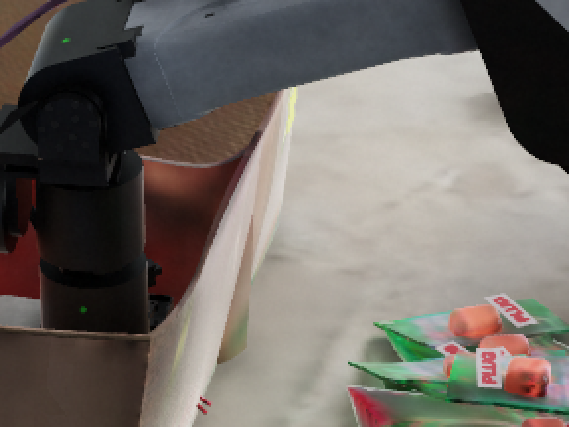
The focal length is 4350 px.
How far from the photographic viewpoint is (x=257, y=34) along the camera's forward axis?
7.119 ft

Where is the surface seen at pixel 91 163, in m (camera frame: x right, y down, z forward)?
(-0.097, -0.025, 2.201)

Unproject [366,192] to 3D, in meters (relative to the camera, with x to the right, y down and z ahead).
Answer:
(0.050, -0.013, 2.638)

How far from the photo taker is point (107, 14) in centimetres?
221.2

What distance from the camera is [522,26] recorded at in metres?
2.12

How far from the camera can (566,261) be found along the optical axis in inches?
101.54

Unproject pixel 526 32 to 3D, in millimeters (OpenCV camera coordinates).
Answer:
(118, -88, 2121)

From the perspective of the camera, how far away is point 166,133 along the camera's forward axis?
2582 millimetres

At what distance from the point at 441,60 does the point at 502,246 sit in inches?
8.77

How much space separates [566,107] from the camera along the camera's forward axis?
2.14 metres

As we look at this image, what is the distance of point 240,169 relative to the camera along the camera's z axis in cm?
236.4

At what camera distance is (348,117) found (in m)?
2.71

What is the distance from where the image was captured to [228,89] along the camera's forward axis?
7.176 ft
